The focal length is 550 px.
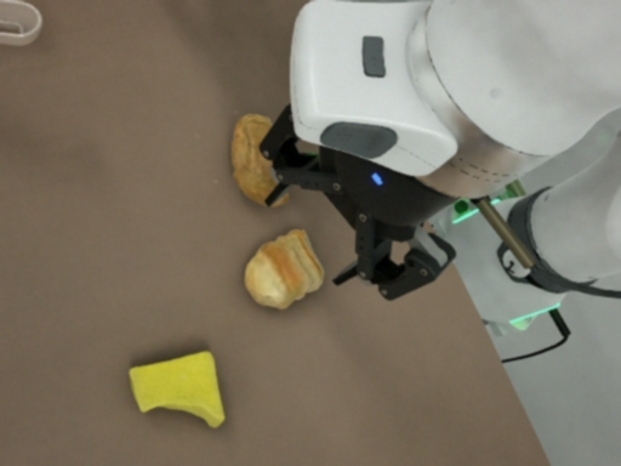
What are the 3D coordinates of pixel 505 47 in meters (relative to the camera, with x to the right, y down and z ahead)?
(0.070, -0.066, 0.196)

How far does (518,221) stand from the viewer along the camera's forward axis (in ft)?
1.999

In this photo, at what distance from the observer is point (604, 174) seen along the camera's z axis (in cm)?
51.2

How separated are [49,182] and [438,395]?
15.21 inches

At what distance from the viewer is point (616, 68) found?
6.98 inches

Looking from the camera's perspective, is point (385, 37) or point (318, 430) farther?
point (318, 430)

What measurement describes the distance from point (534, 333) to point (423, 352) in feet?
2.705

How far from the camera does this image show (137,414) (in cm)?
40.4

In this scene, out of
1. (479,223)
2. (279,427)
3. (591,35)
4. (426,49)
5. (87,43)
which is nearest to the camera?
(591,35)

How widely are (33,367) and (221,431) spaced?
0.145 metres

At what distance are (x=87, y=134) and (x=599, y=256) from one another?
0.490 meters

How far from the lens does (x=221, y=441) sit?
16.64 inches

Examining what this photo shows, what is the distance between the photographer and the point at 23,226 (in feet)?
1.355

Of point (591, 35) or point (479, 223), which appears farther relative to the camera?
point (479, 223)

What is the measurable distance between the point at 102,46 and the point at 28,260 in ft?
0.671

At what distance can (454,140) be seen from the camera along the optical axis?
227 millimetres

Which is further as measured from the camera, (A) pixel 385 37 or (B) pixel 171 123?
(B) pixel 171 123

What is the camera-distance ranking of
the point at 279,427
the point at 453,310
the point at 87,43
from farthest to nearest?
the point at 453,310 > the point at 87,43 > the point at 279,427

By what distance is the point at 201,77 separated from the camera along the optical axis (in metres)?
0.521

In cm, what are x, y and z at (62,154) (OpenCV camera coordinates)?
(-20.1, -6.3, 44.2)

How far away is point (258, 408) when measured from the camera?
442 mm

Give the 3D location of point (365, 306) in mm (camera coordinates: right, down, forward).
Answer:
(52, 69, 511)

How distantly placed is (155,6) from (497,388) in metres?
0.499
